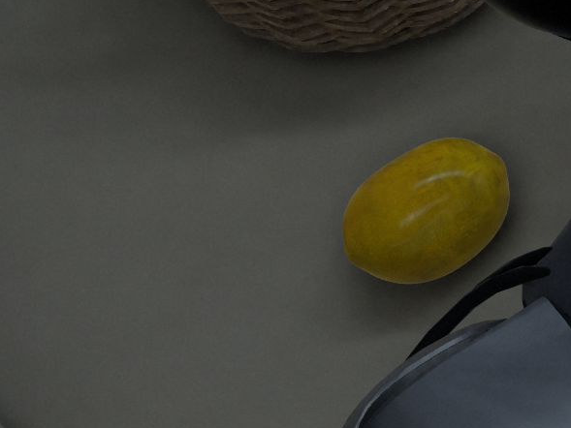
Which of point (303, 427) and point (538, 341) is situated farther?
point (303, 427)

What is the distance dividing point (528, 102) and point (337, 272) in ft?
0.362

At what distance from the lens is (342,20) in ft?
4.888

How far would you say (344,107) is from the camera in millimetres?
1511

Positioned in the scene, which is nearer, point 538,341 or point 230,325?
point 538,341

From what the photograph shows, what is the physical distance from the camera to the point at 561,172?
4.782 ft

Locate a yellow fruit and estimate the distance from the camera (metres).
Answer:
(416,201), 1.414 metres

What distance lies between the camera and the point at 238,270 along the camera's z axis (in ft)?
4.895

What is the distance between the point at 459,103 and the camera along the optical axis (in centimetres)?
149.1

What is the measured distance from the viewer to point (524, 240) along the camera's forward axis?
4.755ft

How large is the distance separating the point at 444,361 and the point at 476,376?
12mm

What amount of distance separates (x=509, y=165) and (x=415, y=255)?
0.248 feet

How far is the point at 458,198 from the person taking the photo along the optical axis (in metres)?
1.415

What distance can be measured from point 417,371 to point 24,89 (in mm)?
517

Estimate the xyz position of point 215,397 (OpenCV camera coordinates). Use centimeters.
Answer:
(-3.0, 7.9, 146.7)

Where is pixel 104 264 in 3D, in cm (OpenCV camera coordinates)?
(-8.0, 2.2, 151.8)

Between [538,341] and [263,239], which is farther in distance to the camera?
[263,239]

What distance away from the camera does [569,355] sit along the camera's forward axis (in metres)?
1.076
